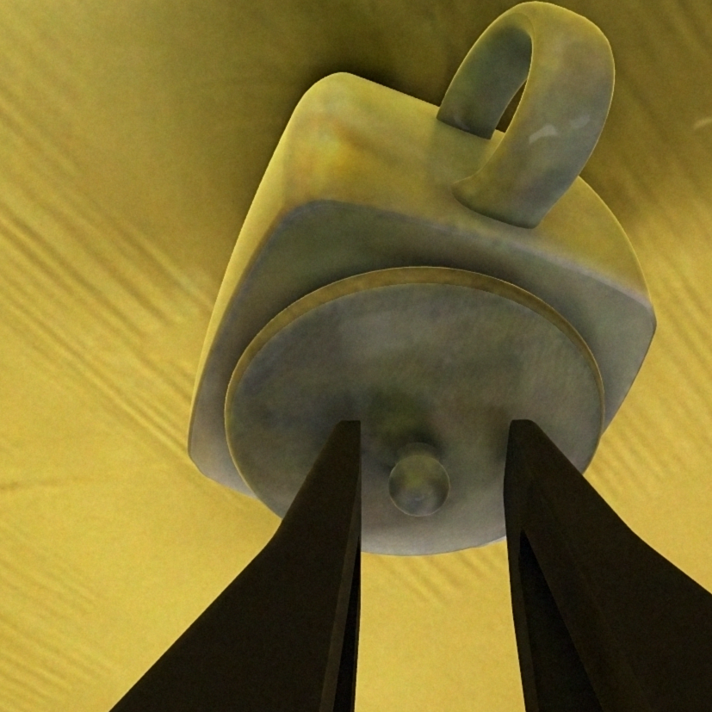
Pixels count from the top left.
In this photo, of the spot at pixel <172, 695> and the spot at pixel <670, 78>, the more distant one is the spot at pixel <670, 78>.
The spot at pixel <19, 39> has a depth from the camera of one hundred seventy-four millimetres.
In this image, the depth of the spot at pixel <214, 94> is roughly one hundred eighty millimetres.
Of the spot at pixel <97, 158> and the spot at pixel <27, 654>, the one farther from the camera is the spot at pixel <27, 654>.
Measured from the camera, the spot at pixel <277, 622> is eighty-four millimetres away.
